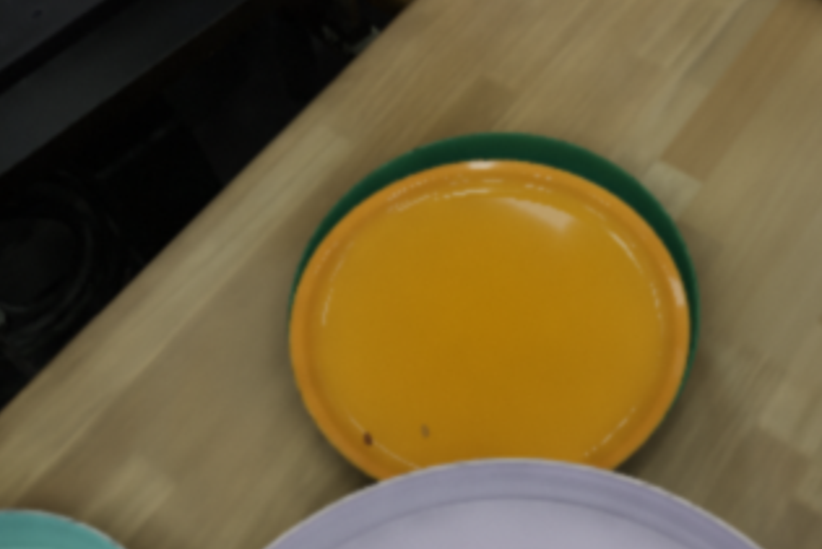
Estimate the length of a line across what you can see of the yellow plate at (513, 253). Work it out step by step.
Physical size ~ 17.8 cm
Edge pixels: (288, 326), (688, 308)
Size in the image = sqrt((688 - 288)**2 + (326 - 308)**2) = 400 px
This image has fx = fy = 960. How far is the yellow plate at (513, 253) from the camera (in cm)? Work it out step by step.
Distance from the camera = focal length * physical size / size in the image = 960 * 17.8 / 400 = 42.7 cm
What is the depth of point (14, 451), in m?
0.432
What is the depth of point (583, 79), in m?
0.519
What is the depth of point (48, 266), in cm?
127.6
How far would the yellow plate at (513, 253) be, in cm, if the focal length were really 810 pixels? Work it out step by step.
Distance from the camera = focal length * physical size / size in the image = 810 * 17.8 / 400 = 36.0 cm
